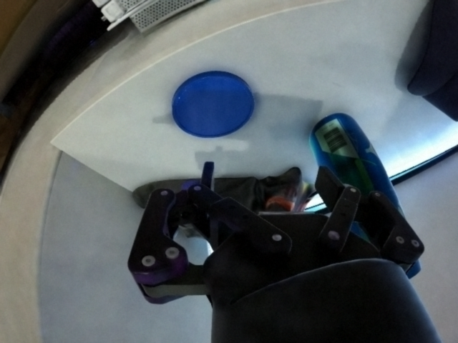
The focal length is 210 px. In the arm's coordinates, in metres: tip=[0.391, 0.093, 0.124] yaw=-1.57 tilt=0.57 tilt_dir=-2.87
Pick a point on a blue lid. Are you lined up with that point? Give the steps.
Blue lid: at (224, 111)
Spot straight below the gripper: (248, 113)
Offset right in the image ~ -0.027 m
Offset up in the image ~ 0.011 m
Image right, in the arm's axes = (cos(yaw), sin(yaw)) = (cos(-1.57), sin(-1.57)) = (0.001, -1.000)
Image up, in the arm's axes = (-sin(yaw), cos(yaw)) = (1.000, 0.001)
Move = offset right * image right + offset up * image up = -0.027 * (0.001, -1.000) + 0.011 * (1.000, 0.001) = (0.011, 0.027) m
New position = tip + move = (0.391, 0.093) + (0.011, 0.027) = (0.402, 0.120) m
Distance to move = sqrt(0.011**2 + 0.027**2) = 0.029 m
Lined up (within 0.02 m)? 0.029 >= 0.02, so no
